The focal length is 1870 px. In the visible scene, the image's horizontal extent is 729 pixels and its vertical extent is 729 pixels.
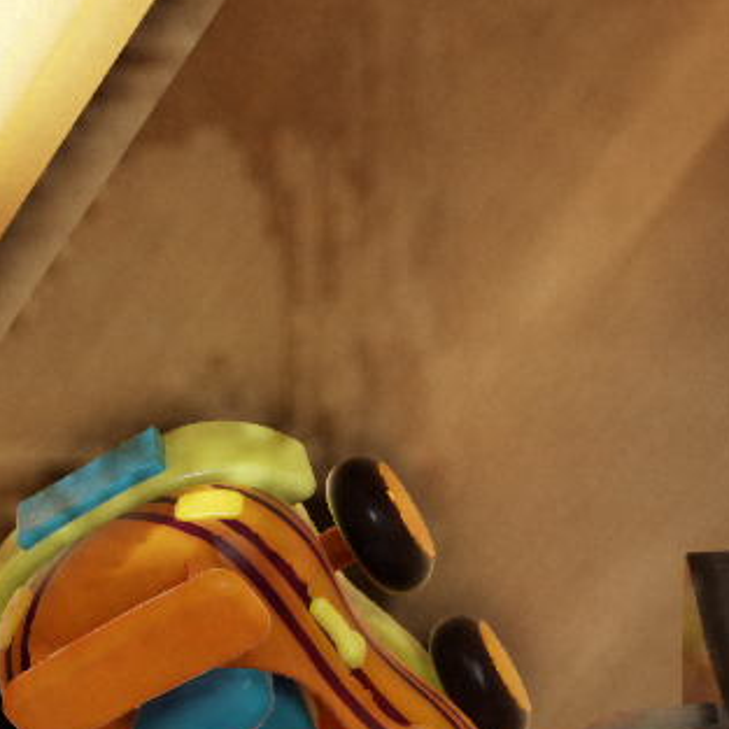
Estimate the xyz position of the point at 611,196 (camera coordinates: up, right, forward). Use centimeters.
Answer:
(3.3, 4.8, 36.4)

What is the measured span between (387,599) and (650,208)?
0.325ft

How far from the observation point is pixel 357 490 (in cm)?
35.9

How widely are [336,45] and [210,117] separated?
0.03m

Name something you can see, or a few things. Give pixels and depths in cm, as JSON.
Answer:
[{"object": "orange toy car", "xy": [208, 650], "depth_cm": 32.4}]

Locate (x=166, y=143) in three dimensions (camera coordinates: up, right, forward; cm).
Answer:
(4.1, -3.7, 35.0)

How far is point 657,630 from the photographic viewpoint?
404 millimetres

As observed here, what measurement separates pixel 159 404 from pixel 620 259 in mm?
95

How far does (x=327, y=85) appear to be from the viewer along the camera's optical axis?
0.35 metres

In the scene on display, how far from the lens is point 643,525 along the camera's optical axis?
393 mm

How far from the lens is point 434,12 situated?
346mm

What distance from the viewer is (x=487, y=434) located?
1.249ft

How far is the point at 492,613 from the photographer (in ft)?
1.30

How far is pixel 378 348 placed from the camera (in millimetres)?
371
